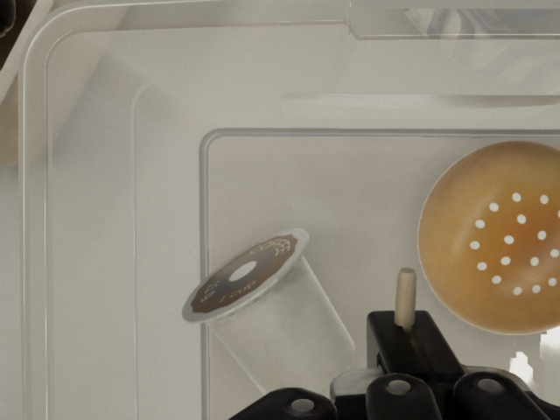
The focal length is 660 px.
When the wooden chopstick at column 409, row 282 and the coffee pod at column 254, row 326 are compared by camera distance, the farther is the coffee pod.
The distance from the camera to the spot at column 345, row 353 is 223mm.
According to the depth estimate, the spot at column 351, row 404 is 126mm from the camera.
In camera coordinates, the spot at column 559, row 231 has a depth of 223mm.
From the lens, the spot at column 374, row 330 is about 153mm away.
